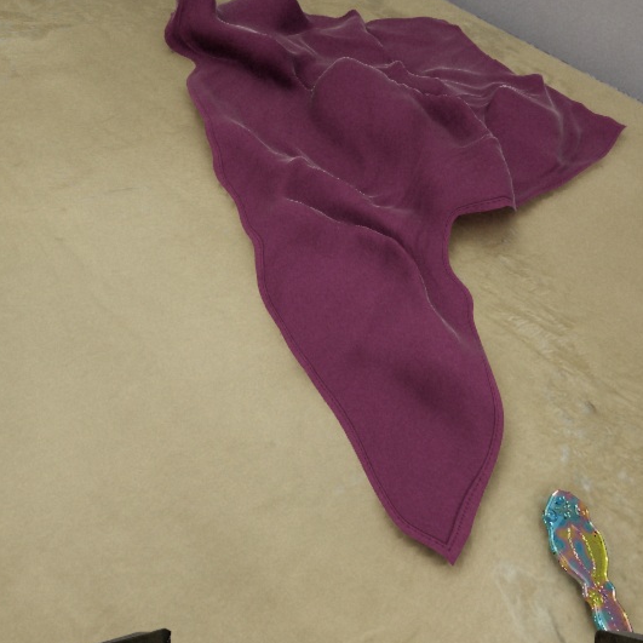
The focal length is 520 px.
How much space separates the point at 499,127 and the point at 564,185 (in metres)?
0.07

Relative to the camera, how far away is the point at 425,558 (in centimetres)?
20.6

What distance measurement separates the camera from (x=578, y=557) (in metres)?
0.21

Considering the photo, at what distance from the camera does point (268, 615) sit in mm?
190

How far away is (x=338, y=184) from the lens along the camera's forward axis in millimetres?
301

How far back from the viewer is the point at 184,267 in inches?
10.66

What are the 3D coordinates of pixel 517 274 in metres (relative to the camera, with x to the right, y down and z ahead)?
(0.118, -0.029, 0.300)

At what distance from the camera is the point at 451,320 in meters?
0.27

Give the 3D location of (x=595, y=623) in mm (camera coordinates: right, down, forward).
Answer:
(104, 113, 195)

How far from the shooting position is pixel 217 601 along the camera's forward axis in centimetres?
19.1

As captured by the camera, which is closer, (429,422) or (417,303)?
(429,422)

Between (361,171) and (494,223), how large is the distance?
9.3cm

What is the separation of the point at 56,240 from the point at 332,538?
0.643 ft

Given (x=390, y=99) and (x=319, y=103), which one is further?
(x=319, y=103)

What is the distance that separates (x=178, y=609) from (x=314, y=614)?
46mm

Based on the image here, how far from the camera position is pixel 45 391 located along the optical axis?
22.6cm
